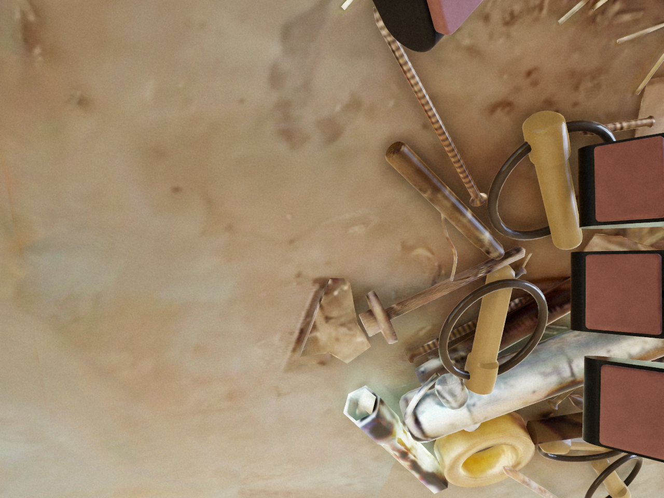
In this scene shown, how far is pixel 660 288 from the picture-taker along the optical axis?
0.148m

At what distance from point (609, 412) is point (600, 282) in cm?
3.9

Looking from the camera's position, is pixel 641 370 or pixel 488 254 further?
pixel 488 254

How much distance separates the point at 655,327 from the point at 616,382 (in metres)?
0.019

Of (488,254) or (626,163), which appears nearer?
(626,163)

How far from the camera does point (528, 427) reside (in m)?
0.268

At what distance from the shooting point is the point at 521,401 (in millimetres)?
224

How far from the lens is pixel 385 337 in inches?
7.53

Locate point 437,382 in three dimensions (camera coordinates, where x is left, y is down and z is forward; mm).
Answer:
(-45, 57, 219)

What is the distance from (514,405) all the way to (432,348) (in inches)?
1.76

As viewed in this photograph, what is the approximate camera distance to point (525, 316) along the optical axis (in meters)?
0.215

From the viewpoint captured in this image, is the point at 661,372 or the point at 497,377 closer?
the point at 661,372

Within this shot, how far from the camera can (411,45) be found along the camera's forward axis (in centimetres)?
11.5

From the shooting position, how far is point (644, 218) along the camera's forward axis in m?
0.149

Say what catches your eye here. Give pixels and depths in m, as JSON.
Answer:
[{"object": "brown pin", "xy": [406, 156], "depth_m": 0.159}, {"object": "flat tan fragment", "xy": [330, 330], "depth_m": 0.208}, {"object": "long brown screw", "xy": [459, 167], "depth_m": 0.169}, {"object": "silvery hexagonal tube socket", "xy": [431, 472], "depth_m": 0.269}, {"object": "tan ring pin", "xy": [549, 160], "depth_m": 0.161}]

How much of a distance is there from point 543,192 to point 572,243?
0.026 meters

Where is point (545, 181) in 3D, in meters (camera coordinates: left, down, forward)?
(-0.071, -0.022, 0.170)

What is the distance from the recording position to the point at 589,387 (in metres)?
0.159
